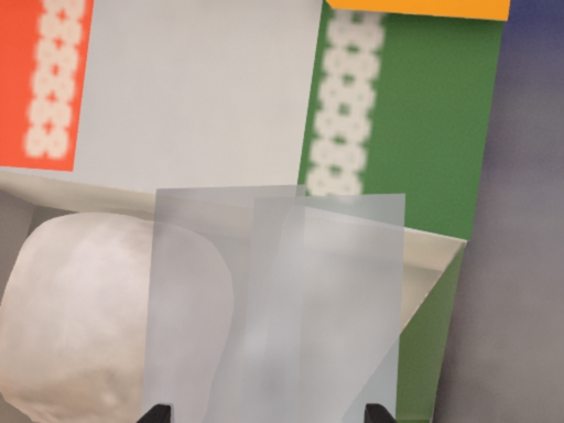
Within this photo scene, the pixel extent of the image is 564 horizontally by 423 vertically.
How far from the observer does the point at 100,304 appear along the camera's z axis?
0.630 feet

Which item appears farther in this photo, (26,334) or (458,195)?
(26,334)

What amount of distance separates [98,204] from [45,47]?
0.058 m

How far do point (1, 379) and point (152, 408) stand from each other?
112 mm

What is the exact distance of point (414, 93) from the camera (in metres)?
0.173

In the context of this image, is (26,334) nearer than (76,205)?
Yes

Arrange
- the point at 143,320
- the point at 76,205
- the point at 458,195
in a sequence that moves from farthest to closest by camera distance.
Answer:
the point at 76,205
the point at 143,320
the point at 458,195

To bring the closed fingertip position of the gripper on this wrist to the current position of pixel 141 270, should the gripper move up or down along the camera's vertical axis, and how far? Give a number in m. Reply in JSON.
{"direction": "up", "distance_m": 0.022}

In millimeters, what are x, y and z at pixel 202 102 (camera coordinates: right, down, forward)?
(-24, -33, 188)

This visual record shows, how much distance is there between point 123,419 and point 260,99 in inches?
4.18

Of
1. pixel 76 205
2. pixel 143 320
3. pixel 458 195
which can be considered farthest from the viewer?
pixel 76 205

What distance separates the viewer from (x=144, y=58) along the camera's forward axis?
7.57 inches

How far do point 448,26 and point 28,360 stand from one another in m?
0.159

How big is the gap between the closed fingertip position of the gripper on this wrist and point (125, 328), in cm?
8.8

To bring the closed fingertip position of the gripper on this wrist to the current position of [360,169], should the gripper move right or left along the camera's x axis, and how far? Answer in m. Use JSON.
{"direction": "right", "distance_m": 0.025}

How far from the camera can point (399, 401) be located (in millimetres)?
191

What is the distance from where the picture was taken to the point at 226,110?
0.611ft

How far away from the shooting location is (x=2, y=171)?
20.4 cm

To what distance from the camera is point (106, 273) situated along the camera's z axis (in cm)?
19.5

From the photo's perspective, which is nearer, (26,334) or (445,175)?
(445,175)

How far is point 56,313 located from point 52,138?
0.055 meters

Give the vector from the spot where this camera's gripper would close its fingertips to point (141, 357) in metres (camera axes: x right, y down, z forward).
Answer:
(-0.040, 0.004, 0.075)

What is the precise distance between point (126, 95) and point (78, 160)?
0.085 feet

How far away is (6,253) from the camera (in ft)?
0.784

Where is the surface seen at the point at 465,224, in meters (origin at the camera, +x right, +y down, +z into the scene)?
(0.050, 0.003, 0.171)

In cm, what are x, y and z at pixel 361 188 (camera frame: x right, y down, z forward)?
(2.3, -0.6, 17.7)

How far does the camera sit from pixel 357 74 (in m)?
0.177
